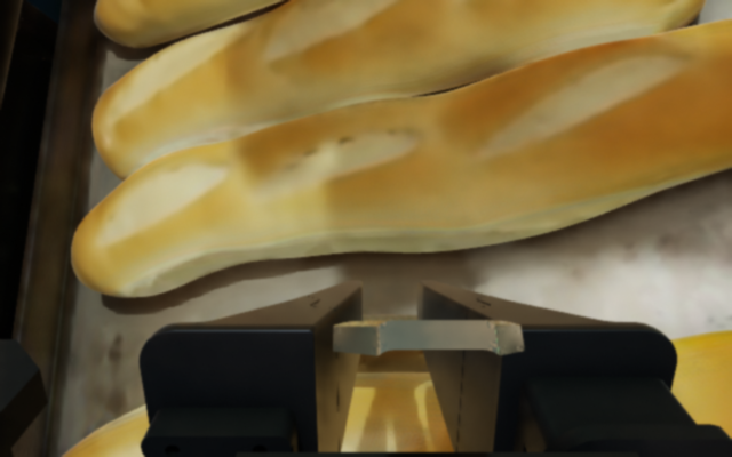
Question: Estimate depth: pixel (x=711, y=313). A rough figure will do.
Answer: About 25 centimeters.

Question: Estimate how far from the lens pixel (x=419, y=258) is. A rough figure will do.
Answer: About 30 centimeters.

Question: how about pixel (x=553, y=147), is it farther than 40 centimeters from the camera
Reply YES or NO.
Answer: NO.

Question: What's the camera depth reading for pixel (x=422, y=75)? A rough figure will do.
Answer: About 30 centimeters.

